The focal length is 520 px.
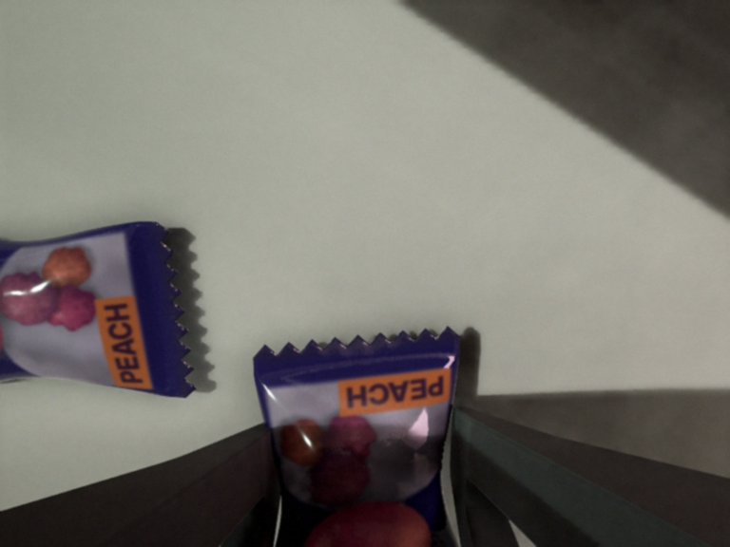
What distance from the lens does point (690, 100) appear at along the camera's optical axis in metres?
0.099

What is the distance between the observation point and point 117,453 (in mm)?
116

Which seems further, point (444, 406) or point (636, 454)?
point (636, 454)

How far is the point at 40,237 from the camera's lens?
0.105 metres

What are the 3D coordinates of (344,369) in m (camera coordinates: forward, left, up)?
(0.090, 0.004, -0.017)

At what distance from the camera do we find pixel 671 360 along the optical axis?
4.38 inches

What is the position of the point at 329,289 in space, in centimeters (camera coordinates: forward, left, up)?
(10.7, 0.7, -0.3)

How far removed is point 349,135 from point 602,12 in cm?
5.2

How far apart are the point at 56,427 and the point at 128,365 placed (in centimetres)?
3.0

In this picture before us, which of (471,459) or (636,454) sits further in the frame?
(636,454)

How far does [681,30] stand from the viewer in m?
0.097

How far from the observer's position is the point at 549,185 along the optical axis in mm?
103

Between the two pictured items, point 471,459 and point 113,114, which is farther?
point 113,114

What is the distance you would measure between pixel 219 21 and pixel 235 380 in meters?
0.071

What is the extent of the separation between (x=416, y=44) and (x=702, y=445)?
0.106 metres

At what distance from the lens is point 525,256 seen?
106 mm

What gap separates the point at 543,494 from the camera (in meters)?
0.052
